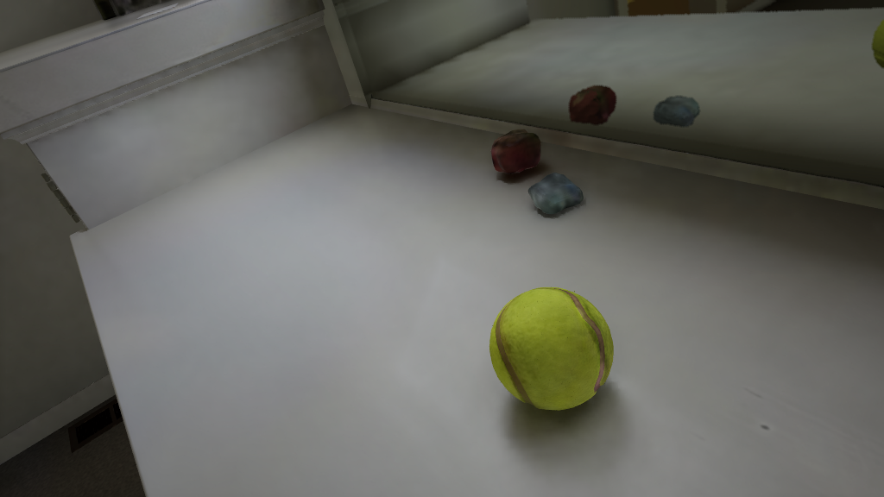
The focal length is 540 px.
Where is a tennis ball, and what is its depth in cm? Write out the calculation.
Pixel: (571, 341)
Endpoints: (536, 288), (566, 408)
Apparent size = sqrt((566 - 536)^2 + (408 - 288)^2) = 124 px
True size: about 6.1 cm
Distance from the camera = focal length * true size / apparent size = 540 * 6.1 / 124 = 26.6 cm
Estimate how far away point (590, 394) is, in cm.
26.8
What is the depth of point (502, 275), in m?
0.404
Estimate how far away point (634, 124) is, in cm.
47.6
